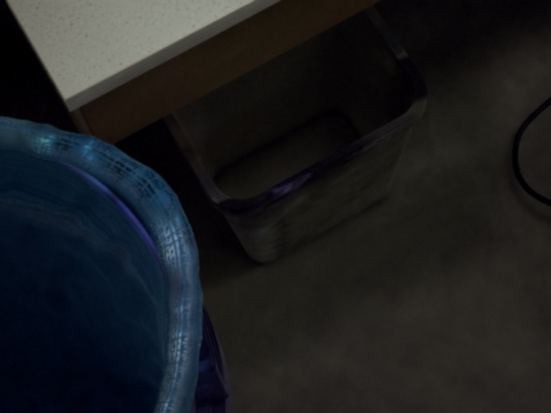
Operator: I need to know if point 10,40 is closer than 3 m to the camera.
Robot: yep
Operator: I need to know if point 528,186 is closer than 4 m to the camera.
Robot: yep
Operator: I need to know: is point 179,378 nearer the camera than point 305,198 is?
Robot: yep
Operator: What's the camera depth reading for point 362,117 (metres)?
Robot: about 2.07 m
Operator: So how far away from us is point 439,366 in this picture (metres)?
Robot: about 2.00 m
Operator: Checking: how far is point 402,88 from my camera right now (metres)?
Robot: about 1.83 m
